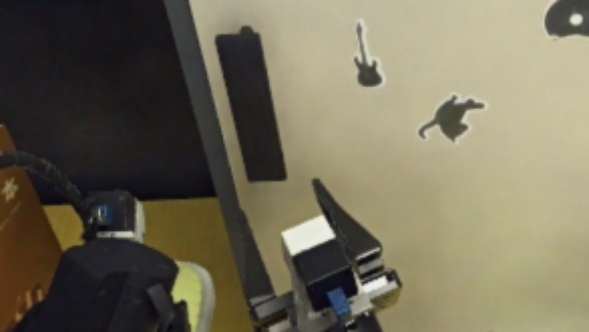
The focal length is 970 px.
How far off is the spot at (473, 17) from whoever took this picture? -> 661 millimetres
How far off is the spot at (541, 226) from whoever took this picture? -> 814 millimetres
How far off is the spot at (555, 79) from whoever took this picture? -> 697 millimetres
How far off is the spot at (314, 93) from whoever took this picture? -> 721 millimetres
How far off is the spot at (252, 194) from whoever took this picture? -> 806 millimetres
How far off is the spot at (101, 63) from whoever took this picture? -> 1243 millimetres
